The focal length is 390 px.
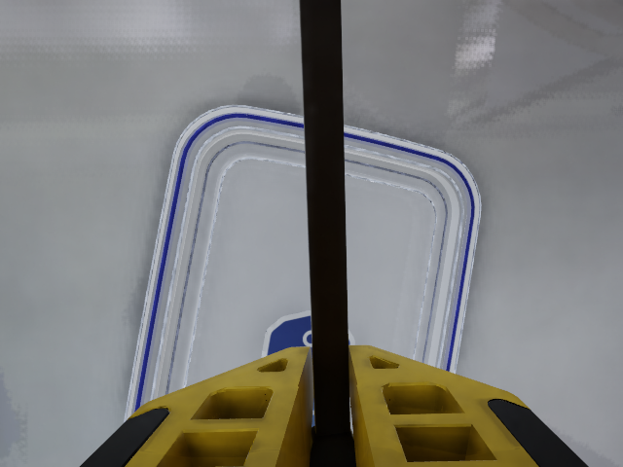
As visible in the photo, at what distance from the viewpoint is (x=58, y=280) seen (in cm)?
15.0

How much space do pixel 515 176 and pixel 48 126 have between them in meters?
0.191

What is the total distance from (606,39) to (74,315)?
0.261m

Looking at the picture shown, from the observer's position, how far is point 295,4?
16.0cm

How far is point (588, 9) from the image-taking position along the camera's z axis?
0.179 meters

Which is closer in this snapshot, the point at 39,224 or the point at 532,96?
the point at 39,224

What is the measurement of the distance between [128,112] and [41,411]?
0.116 metres

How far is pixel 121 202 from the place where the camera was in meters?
0.152

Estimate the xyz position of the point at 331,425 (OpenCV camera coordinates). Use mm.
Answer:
(4, 42, 87)

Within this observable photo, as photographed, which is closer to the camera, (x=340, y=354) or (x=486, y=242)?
(x=340, y=354)

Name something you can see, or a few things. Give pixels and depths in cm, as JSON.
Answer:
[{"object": "black long scoop", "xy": [320, 239], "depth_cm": 8.0}]

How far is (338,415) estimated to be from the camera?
87 mm

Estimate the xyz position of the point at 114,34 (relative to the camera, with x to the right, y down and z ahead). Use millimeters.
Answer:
(-73, -74, 150)

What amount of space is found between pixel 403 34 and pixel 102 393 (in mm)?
188

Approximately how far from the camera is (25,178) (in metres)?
0.147

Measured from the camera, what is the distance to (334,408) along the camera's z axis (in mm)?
86

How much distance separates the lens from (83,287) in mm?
151

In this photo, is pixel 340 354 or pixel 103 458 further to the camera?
pixel 340 354
